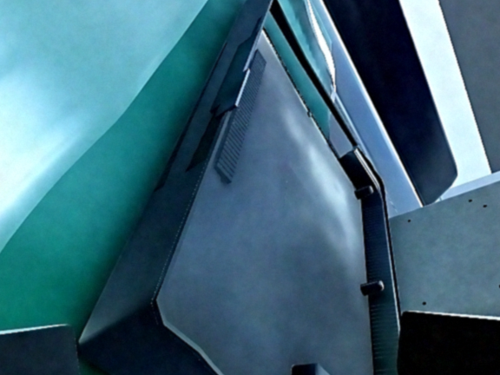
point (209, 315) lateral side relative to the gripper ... left
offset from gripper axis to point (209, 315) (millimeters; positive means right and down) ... (-22, 43)
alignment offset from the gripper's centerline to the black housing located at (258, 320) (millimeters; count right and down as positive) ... (4, 62)
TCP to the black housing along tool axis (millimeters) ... 148
